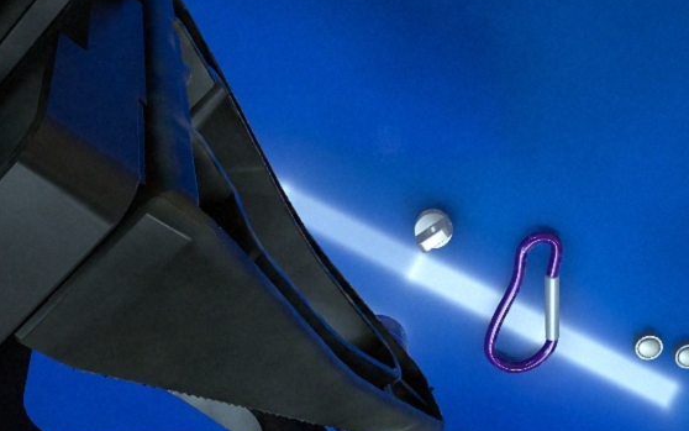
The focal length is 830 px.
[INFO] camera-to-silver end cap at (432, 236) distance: 0.231 metres
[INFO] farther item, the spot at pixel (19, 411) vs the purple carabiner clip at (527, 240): The purple carabiner clip at (527, 240)
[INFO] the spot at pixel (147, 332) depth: 0.075 metres
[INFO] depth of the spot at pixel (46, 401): 0.272 metres
